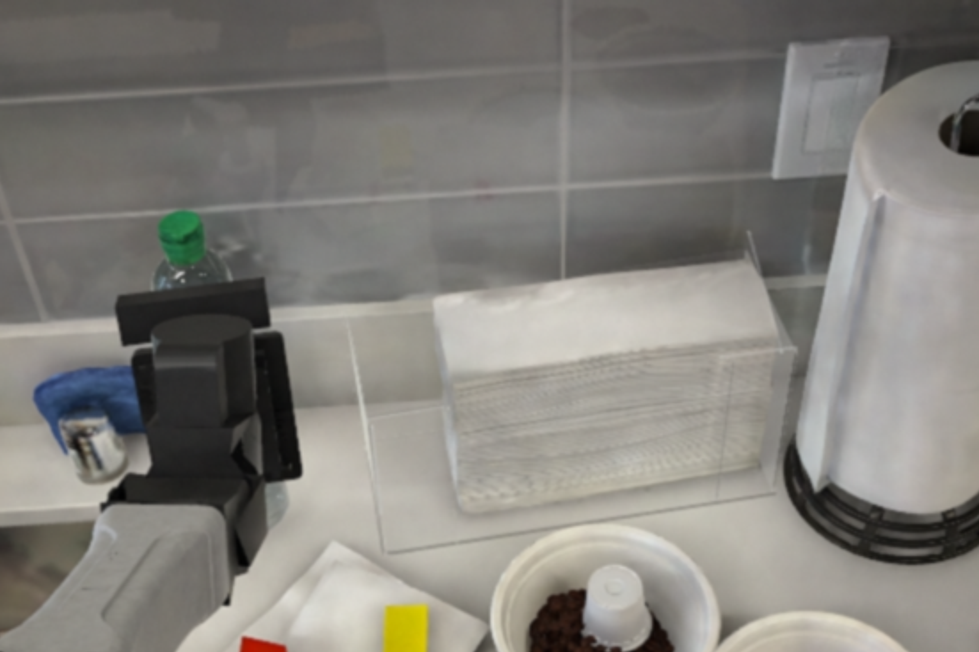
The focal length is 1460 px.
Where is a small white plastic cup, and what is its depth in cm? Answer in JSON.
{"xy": [622, 590], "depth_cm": 98.6}
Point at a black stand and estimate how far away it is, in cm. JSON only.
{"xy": [795, 461], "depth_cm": 111.4}
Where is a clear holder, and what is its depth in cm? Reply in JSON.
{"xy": [414, 395], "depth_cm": 113.1}
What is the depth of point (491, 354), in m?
1.001
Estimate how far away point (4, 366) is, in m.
1.148
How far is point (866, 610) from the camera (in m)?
1.046
